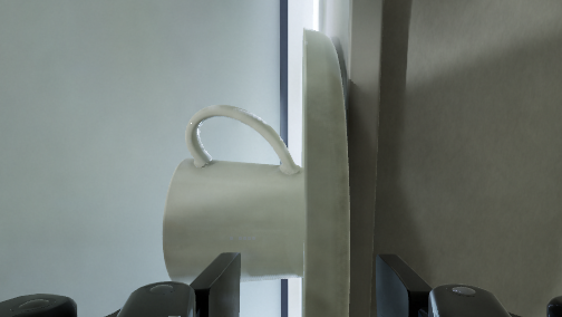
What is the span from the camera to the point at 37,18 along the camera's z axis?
0.551m

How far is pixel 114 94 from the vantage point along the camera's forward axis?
56.4 centimetres

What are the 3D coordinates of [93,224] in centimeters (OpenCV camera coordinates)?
(-31.0, 10.9, 60.4)

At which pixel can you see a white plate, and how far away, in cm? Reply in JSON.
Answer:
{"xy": [325, 263], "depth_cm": 13.3}

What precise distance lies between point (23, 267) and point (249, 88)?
48.8 centimetres

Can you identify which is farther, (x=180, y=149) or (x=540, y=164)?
(x=180, y=149)

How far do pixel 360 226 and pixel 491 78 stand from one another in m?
0.108

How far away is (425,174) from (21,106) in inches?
24.63

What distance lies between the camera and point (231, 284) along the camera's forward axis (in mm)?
95

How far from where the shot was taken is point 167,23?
0.540 m

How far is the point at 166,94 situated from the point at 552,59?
50.0cm

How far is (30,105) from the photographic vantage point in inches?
22.65

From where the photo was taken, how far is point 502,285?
20.6 centimetres

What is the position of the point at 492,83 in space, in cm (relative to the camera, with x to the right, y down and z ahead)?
(11.7, -4.2, 18.6)

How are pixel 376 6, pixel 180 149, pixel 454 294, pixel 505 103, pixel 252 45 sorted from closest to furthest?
pixel 454 294
pixel 376 6
pixel 505 103
pixel 252 45
pixel 180 149

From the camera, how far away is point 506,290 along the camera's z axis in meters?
0.206

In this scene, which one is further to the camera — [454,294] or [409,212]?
[409,212]

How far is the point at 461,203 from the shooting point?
198mm
